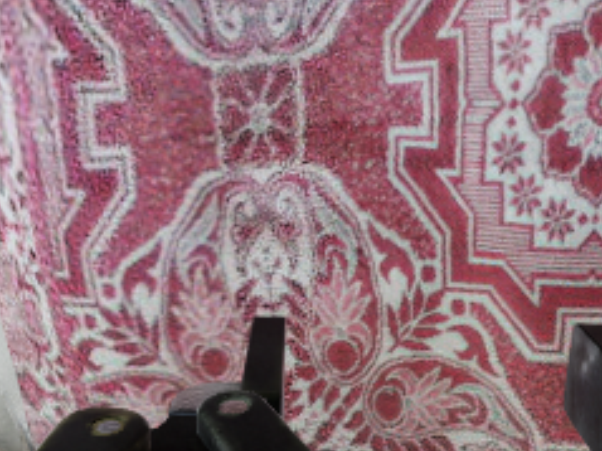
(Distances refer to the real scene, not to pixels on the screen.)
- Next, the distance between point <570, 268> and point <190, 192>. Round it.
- 15 cm
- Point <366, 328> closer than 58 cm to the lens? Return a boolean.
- True
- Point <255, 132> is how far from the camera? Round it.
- 29 cm
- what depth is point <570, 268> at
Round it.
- 28 cm
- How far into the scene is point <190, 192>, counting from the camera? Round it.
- 29 cm
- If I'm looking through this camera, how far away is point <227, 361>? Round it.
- 32 cm
